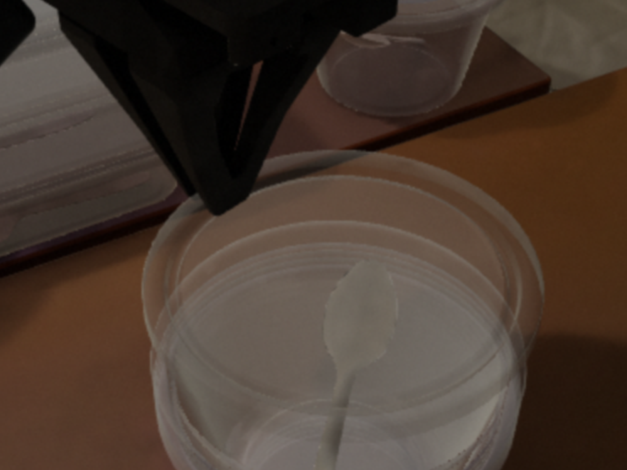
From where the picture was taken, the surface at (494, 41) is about 0.640 metres away.
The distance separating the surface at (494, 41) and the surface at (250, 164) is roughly 0.334 metres.
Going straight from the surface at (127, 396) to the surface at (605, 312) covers 0.208 metres.
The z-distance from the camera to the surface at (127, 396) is 0.442 metres.
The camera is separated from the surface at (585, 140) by 0.572 metres.
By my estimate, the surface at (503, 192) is 0.540 metres from the camera.
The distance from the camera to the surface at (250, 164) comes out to 0.344 metres.
